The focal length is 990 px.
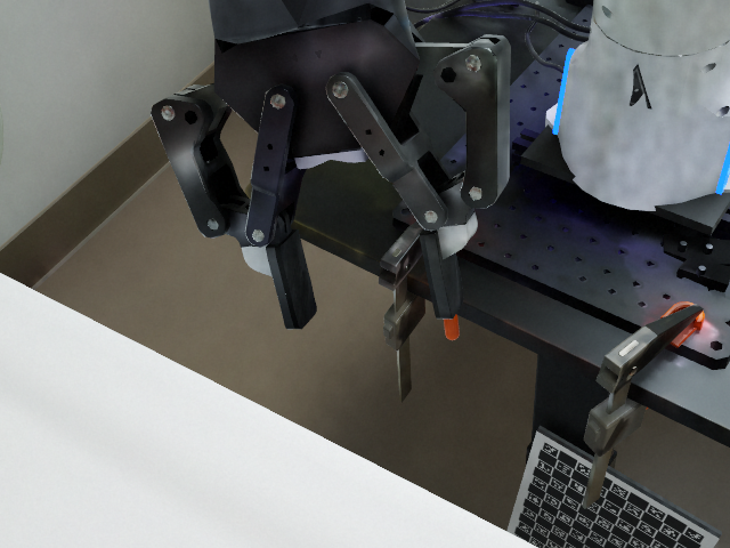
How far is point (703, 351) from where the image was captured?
74.3 cm

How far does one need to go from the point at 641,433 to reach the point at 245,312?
72.6 cm

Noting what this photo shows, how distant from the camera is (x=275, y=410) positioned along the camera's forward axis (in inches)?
65.84

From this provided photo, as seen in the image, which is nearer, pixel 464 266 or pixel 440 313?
pixel 440 313

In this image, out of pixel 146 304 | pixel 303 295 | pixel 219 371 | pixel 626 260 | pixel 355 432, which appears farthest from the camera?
pixel 146 304

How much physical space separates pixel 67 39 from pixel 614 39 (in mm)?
1289

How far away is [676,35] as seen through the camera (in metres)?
0.700

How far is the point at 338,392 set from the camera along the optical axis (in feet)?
5.536

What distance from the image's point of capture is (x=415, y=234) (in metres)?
0.800

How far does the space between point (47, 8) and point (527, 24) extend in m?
0.987

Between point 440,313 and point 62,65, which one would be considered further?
point 62,65

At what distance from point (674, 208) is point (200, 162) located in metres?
0.509

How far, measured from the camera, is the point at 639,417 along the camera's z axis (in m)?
0.769

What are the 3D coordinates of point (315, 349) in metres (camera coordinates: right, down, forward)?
(-0.088, 0.134, 1.753)

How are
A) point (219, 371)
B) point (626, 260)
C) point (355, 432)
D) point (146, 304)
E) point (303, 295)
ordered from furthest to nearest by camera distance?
point (146, 304)
point (219, 371)
point (355, 432)
point (626, 260)
point (303, 295)

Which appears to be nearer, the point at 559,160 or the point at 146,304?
the point at 559,160

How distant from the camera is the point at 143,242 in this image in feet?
6.463

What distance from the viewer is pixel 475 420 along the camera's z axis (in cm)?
162.7

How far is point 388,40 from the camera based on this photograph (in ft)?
1.171

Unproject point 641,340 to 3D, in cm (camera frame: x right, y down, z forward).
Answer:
(19.6, 4.7, 70.6)

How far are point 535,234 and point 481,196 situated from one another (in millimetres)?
485

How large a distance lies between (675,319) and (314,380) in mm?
1039

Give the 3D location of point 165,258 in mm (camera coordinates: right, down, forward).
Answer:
(-388, -30, 1935)
